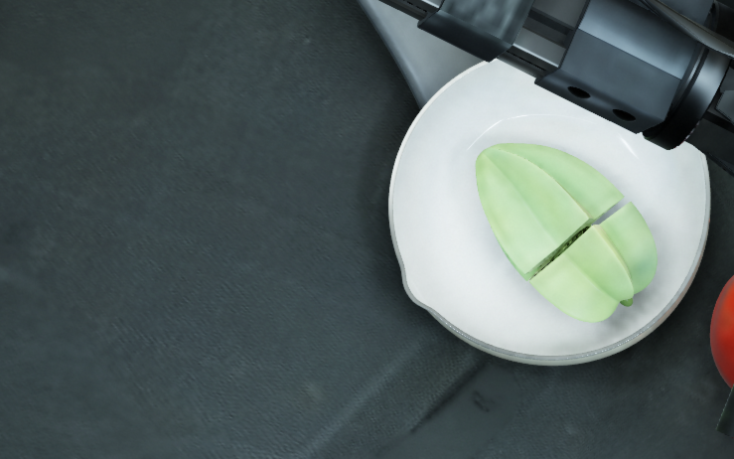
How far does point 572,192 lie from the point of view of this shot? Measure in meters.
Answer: 1.45
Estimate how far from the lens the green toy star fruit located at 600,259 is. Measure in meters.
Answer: 1.43
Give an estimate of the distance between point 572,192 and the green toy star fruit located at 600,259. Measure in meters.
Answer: 0.03
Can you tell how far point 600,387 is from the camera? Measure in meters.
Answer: 1.46
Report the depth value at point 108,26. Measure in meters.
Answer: 1.52
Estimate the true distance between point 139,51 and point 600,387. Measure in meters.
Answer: 0.22
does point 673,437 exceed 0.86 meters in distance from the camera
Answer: yes
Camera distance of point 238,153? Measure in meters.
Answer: 1.50
